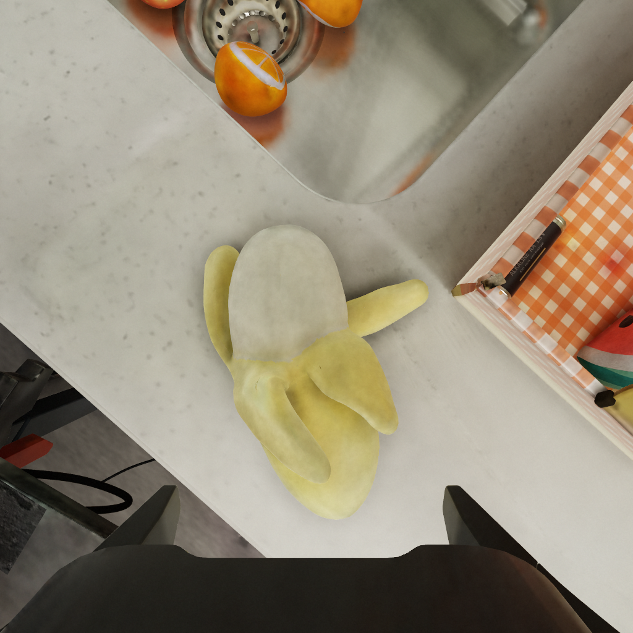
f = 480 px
> How close are the fingertips to point (30, 52), distance-wise in centimeters? Leave out the unit.
24.4
> According to the camera on the gripper, do we move up or down to point at point (345, 50)?
up
> Describe the move, relative to the hand, that would put the fingertips at point (267, 84). I need it in centimeters.
left: 3.4; up: 12.7; forward: 26.5
> Say whether the arm needs to shift left or right to align with point (345, 50).
right
